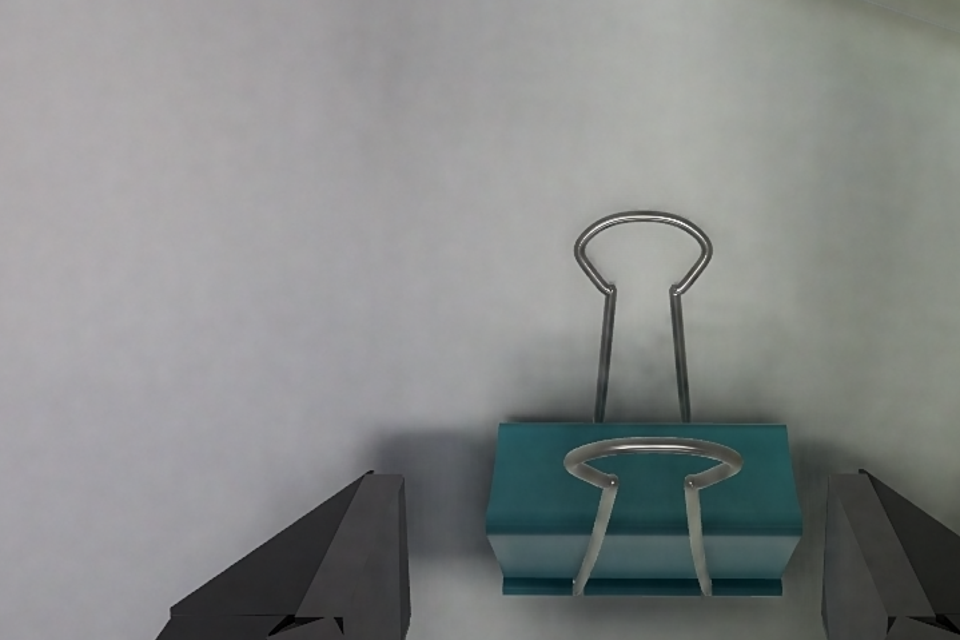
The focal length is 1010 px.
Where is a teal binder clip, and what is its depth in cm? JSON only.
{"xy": [735, 513], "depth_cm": 15.9}
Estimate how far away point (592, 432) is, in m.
0.173
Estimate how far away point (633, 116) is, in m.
0.167
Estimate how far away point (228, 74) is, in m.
0.166
